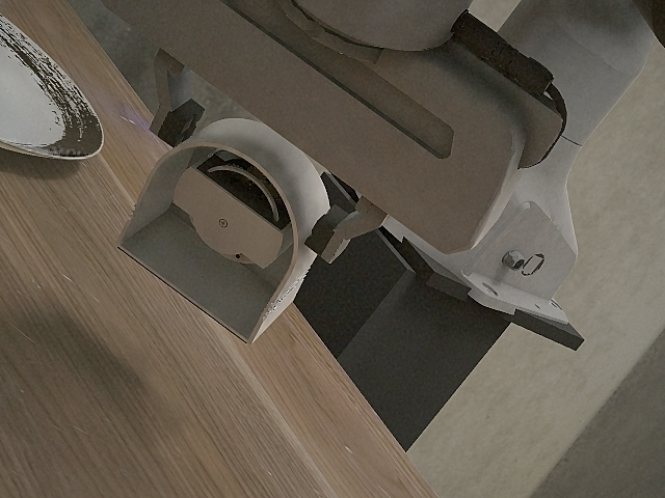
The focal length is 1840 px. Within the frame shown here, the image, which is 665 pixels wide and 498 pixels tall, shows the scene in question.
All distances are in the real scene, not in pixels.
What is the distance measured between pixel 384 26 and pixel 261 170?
0.362 feet

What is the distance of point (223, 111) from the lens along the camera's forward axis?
1.988m

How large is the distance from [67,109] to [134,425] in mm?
357

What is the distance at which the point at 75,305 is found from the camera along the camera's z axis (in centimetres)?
91.3

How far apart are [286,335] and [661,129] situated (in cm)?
134.6

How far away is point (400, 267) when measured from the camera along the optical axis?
1422 millimetres

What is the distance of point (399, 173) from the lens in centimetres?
76.5

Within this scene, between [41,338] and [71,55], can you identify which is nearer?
[41,338]

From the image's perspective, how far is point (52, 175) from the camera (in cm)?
105.6

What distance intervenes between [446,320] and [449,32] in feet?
2.448

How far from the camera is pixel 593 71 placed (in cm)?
141.6

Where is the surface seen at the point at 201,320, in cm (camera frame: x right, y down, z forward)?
(-7.2, 3.9, 101.3)

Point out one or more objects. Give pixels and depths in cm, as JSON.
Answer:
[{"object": "white timer", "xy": [230, 259], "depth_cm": 88.1}]

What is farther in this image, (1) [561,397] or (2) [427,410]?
(1) [561,397]

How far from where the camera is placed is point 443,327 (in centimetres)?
147.7

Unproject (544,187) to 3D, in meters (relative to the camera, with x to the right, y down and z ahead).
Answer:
(0.168, -0.049, 1.458)

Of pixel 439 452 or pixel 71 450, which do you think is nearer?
pixel 71 450

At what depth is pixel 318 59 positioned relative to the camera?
762 mm
